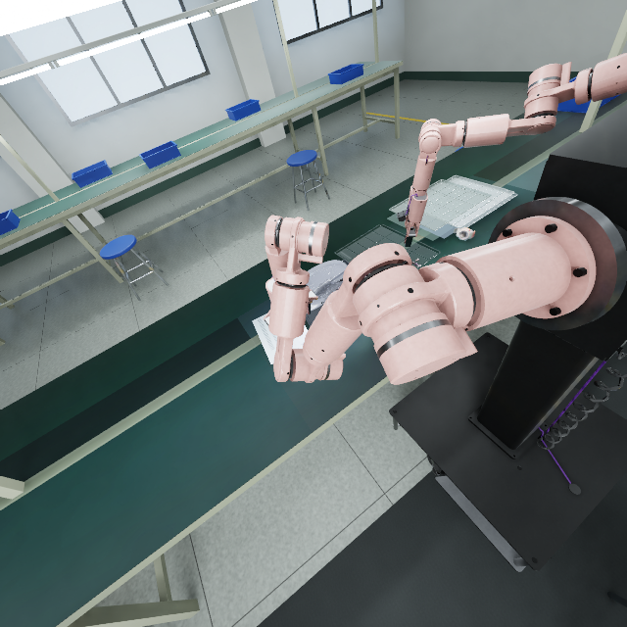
Which one is more distant from the lens: the spot at (604, 429) or the spot at (240, 478)?
=> The spot at (604, 429)
What's the depth to the spot at (519, 333)?
=> 0.667 metres
Find the distance between the spot at (599, 307) and the camera.
=> 0.322 metres
How far from the camera would you say the spot at (347, 624) is?
=> 1.019 metres
Determine whether the spot at (218, 467) is positioned at a distance of less than 1 metre from the camera. Answer yes or no.
=> Yes
distance camera the spot at (491, 122)
=> 0.739 metres
The spot at (240, 478) is how far from the spot at (519, 333)?
=> 0.722 metres
